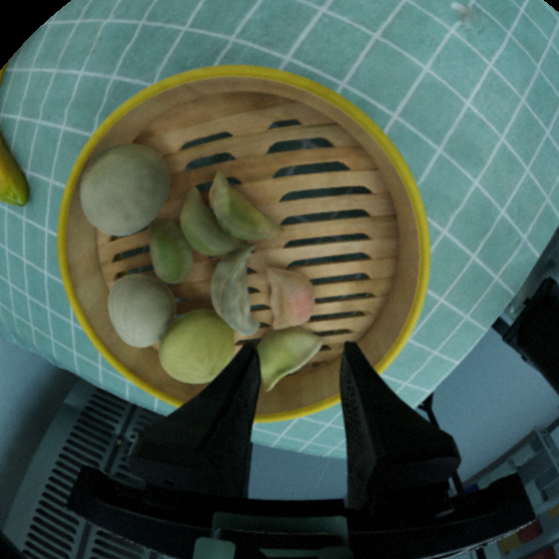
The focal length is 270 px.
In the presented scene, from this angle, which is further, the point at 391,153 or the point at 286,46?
the point at 286,46

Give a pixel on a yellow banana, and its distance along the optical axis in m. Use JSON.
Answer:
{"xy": [24, 201], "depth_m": 0.160}

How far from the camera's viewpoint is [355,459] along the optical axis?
2.73 inches

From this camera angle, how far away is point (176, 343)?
0.480 ft

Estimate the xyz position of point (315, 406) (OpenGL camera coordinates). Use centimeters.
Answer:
(2.3, -8.7, -16.9)

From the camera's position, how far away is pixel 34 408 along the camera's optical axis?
0.38 m

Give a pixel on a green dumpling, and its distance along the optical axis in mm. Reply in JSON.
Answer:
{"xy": [165, 264], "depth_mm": 152}

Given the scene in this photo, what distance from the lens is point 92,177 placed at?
0.351 ft

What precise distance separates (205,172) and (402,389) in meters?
0.27

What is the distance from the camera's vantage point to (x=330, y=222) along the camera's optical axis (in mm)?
153

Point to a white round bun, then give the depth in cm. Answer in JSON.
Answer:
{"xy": [138, 318], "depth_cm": 14.0}

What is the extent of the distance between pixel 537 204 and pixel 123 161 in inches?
11.81

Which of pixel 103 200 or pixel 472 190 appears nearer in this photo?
pixel 103 200

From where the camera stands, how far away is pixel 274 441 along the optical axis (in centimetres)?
29.4

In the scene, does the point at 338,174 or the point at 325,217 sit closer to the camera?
the point at 338,174

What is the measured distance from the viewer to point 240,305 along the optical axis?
0.528 ft

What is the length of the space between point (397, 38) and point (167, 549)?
0.830 feet

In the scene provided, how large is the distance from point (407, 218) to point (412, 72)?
109 mm

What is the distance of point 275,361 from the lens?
168 millimetres

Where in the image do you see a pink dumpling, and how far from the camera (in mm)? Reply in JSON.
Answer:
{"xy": [286, 284], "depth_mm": 156}

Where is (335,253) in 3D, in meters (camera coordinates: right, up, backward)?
(0.034, 0.016, -0.161)
